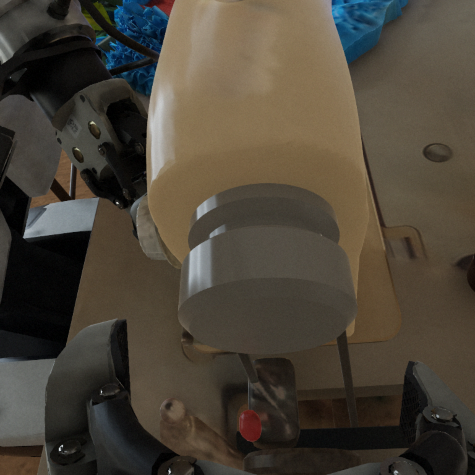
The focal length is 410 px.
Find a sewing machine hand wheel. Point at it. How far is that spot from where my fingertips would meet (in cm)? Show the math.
Where the fingertips would meet: pixel (261, 364), depth ≈ 16.4 cm
Sewing machine hand wheel: pixel (281, 276), depth ≈ 14.1 cm
Ahead = object depth - fingertip depth = 14.1 - 16.4 = -2.3 cm
Right of the fingertips ≈ 0.5 cm
Down from the fingertips ≈ -3.8 cm
Total distance = √(ahead² + right² + down²) = √((-2.3)² + 0.5² + (-3.8)²) = 4.5 cm
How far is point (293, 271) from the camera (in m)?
0.142
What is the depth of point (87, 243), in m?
1.020
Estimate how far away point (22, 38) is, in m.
0.262
